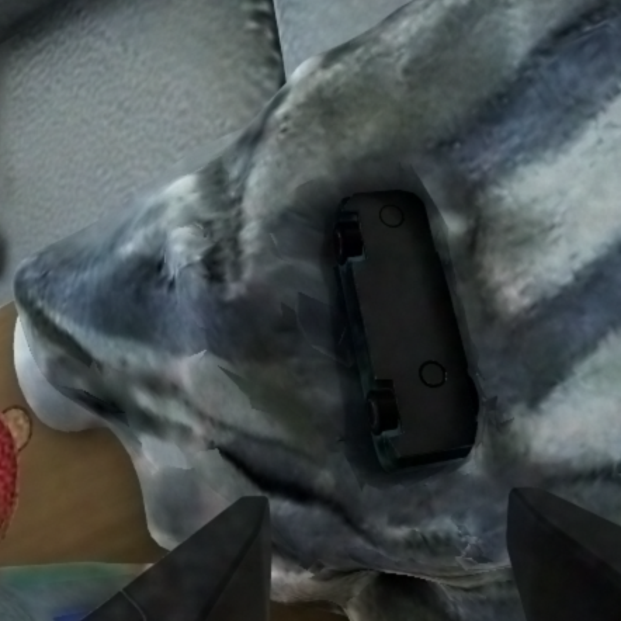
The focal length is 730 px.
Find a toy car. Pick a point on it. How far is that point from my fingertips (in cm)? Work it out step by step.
Where the fingertips would meet: at (388, 524), depth ~ 11.2 cm
Toy car: at (377, 228), depth ~ 17.4 cm
Forward = object depth - fingertip depth = 17.4 - 11.2 = 6.2 cm
Right of the fingertips ~ 0.1 cm
Down from the fingertips ~ -5.8 cm
Straight-line distance = sqrt(forward**2 + right**2 + down**2) = sqrt(6.2**2 + 0.1**2 + (-5.8)**2) = 8.5 cm
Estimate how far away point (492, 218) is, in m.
0.16
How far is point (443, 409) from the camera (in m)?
0.16
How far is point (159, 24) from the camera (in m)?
0.95
